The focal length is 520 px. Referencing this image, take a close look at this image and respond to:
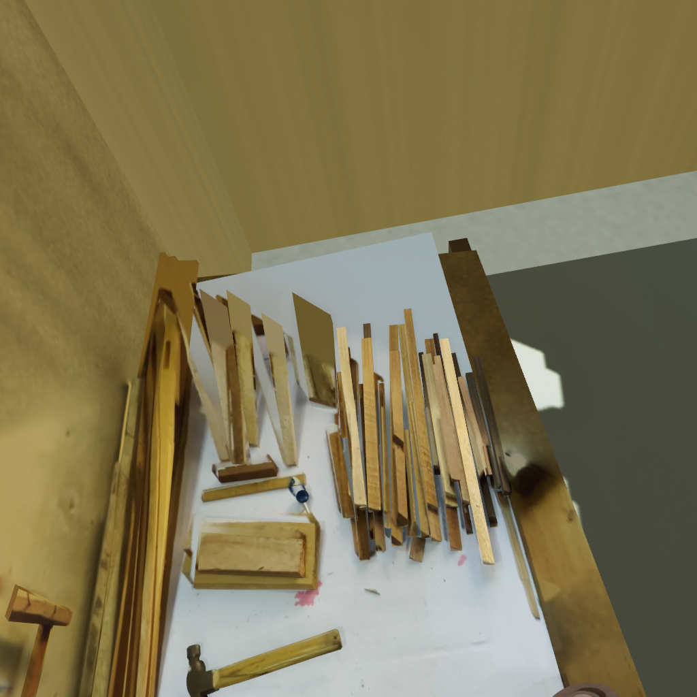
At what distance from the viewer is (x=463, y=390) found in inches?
41.72

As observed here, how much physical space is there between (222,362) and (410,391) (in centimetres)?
39.9

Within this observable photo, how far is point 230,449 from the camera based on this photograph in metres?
1.065

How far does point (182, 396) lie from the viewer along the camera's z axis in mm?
1180

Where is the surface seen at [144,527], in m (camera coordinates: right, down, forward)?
(-0.390, 0.343, 0.985)

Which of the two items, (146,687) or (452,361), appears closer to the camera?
(146,687)

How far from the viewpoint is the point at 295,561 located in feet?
2.919

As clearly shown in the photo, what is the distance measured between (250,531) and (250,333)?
0.405m

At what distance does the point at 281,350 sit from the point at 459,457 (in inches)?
16.20

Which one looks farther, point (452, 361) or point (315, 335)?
point (315, 335)

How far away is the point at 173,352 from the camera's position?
1.245 m

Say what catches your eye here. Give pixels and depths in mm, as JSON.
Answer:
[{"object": "dark wooden block", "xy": [265, 472], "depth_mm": 1025}, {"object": "light brown batten", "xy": [370, 452], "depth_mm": 1008}, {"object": "leaning wooden strips", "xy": [239, 346], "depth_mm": 1121}]

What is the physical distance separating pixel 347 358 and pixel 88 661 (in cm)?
71.2

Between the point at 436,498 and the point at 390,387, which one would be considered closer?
the point at 436,498

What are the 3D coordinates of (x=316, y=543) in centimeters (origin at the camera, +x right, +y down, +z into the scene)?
(-5.9, 35.4, 93.4)

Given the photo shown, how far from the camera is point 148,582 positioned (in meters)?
0.926

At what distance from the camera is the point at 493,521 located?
905mm

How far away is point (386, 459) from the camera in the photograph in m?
1.007
